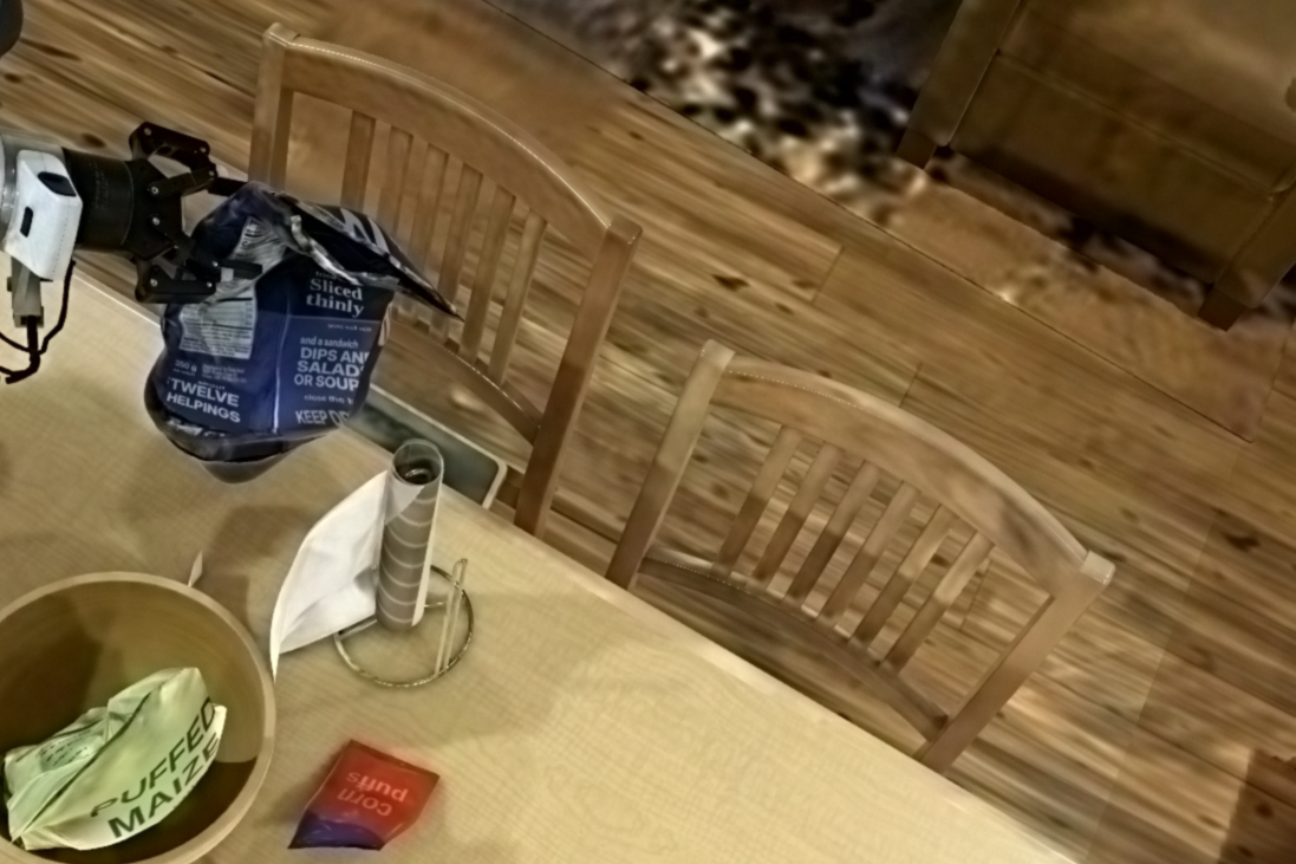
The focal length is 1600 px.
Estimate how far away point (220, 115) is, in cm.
278.9
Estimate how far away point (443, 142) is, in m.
1.745
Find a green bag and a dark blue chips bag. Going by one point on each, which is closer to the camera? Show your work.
Green bag: pixel (118, 741), depth ≈ 111.6 cm
Dark blue chips bag: pixel (321, 332), depth ≈ 144.8 cm
Depths: 111.6 < 144.8
Closer to the camera: green bag
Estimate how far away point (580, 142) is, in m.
2.874
